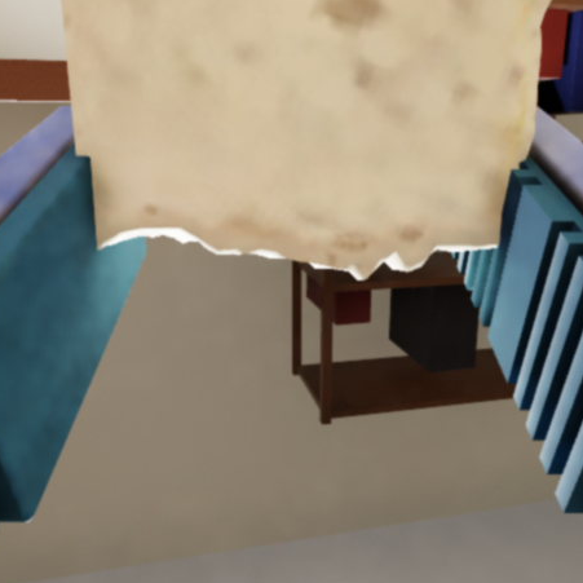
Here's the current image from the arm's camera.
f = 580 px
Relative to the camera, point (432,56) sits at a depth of 6 centimeters.
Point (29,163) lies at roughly 6 centimeters from the camera.
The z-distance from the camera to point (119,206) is 6 centimeters.
